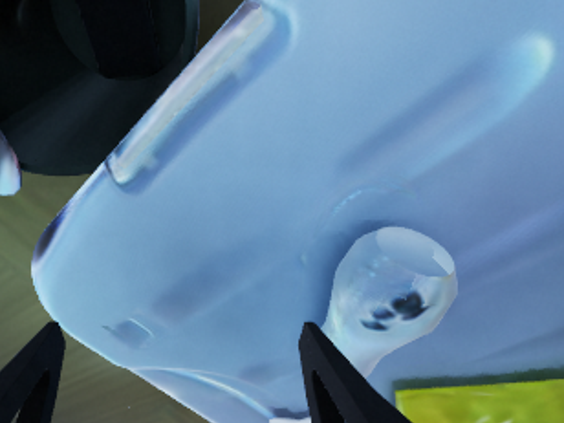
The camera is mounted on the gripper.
### distance from camera to the point at (438, 173) (inches)? Answer in JSON.
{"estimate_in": 8.4}

### The point at (436, 405) and the white game controller at (398, 271): which is further from the camera? Answer in JSON.
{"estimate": "point at (436, 405)"}

### Estimate the distance from the camera to the light blue storage box at (189, 77). Measure in inches. Answer in JSON.
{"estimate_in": 6.7}

### Find the depth of the point at (381, 173). Measure in inches. Answer in JSON.
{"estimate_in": 8.2}

### Estimate depth: the point at (519, 286). Measure in inches. Answer in JSON.
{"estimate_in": 10.3}

### Find the distance between the point at (451, 65) and the camera. Measure in inches. Answer in JSON.
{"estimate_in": 7.3}

### what is distance between the point at (381, 173) and the white game controller at (398, 271)
Measure in inches. Answer in JSON.
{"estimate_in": 2.1}

